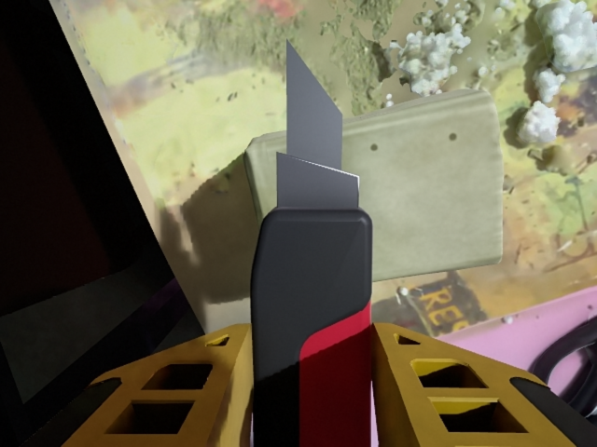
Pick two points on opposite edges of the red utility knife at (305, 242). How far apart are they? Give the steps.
Physical span ≈ 2.8 cm
Endpoints: (256, 242), (373, 243)
Span in pixels = √((373 - 256)² + (243 - 242)²) = 117 px
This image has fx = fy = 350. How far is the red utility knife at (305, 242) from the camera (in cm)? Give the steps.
Distance from the camera = focal length × physical span / span in pixels = 350 × 2.8 / 117 = 8.4 cm
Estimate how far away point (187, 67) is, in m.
0.200
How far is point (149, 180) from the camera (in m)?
0.213
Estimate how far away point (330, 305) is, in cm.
8.6
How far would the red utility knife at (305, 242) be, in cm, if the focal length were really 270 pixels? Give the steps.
Distance from the camera = focal length × physical span / span in pixels = 270 × 2.8 / 117 = 6.5 cm
